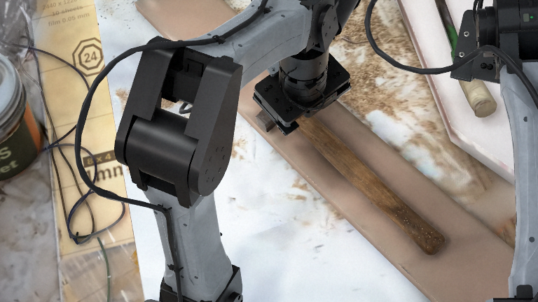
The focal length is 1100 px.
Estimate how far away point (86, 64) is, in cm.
317.9
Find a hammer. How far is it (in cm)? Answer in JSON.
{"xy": [411, 226], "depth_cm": 133.1}
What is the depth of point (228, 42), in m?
1.033
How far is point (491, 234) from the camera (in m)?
1.337
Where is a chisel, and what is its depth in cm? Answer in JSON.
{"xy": [480, 96], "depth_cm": 137.5}
